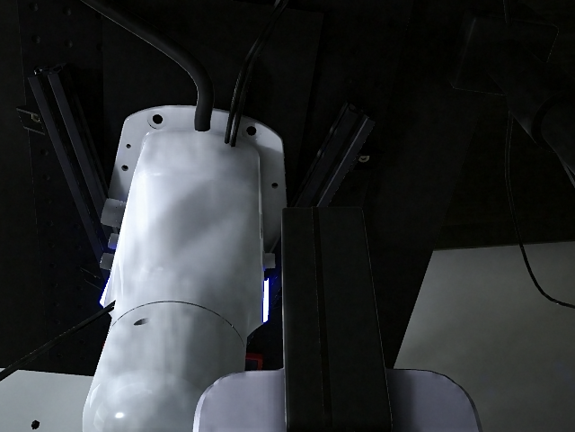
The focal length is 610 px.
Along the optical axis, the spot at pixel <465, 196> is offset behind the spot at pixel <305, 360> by 1.541 m.
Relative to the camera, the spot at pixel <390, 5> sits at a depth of 0.479 m.
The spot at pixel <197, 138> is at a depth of 0.511 m.
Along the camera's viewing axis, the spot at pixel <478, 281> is 1.474 m out.
